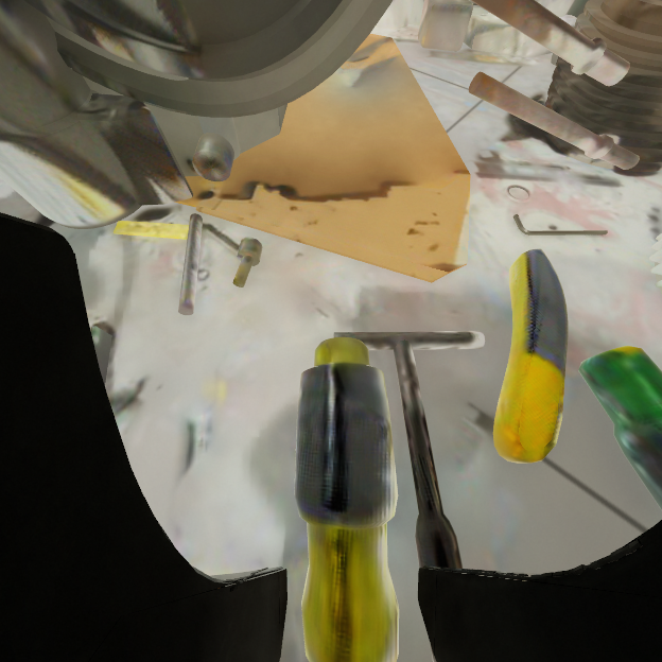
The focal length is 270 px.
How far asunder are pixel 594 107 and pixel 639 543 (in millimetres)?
315

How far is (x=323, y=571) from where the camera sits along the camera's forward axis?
0.291 ft

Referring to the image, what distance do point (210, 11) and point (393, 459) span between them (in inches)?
8.08

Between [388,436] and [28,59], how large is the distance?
0.739 ft

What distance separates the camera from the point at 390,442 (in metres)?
0.106

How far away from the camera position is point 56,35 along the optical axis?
13.1cm

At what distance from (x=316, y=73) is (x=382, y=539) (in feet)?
0.681

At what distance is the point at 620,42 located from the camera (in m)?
0.194

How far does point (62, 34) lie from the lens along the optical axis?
13.3 cm

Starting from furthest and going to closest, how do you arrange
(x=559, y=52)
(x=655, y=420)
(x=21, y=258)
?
1. (x=559, y=52)
2. (x=655, y=420)
3. (x=21, y=258)

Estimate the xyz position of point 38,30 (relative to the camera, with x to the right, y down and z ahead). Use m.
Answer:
(-0.131, -0.135, 0.122)

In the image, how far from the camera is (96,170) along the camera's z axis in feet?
0.519

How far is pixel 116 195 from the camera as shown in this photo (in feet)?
0.569

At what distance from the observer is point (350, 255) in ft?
0.585

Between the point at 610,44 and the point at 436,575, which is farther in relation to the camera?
the point at 610,44

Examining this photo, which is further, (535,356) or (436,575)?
(535,356)

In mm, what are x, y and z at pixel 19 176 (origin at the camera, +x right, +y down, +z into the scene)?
(-167, -83, 146)
